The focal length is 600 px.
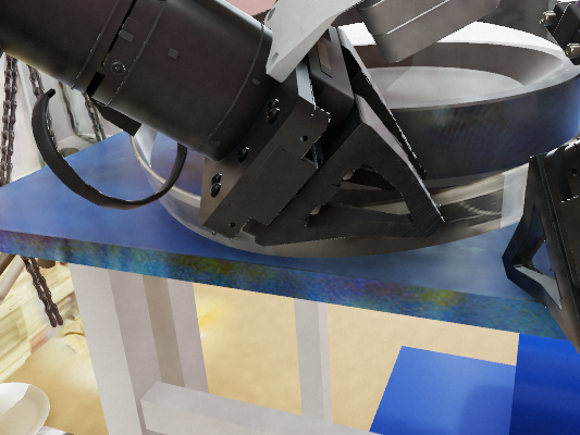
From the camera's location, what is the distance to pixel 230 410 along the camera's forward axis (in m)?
0.632

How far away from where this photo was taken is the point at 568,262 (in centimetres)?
19.9

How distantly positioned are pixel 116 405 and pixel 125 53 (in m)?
0.549

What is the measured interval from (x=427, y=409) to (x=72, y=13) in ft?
2.872

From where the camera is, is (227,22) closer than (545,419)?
Yes

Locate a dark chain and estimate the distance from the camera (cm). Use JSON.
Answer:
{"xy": [13, 88], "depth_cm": 48.6}

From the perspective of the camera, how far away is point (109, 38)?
197mm

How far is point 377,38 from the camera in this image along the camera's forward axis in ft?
0.665

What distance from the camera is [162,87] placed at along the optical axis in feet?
0.684

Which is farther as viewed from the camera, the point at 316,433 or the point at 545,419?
the point at 545,419

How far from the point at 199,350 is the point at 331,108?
60.9cm

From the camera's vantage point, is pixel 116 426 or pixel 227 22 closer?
pixel 227 22

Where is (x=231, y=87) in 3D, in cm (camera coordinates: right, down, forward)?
(-2.1, -4.6, 21.3)

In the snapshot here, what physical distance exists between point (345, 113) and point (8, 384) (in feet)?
5.280

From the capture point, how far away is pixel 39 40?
19.6 cm

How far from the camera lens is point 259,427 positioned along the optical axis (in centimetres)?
60.6

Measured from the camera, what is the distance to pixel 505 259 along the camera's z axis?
10.74 inches

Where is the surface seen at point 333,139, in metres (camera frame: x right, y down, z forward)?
(0.016, -0.029, 0.221)
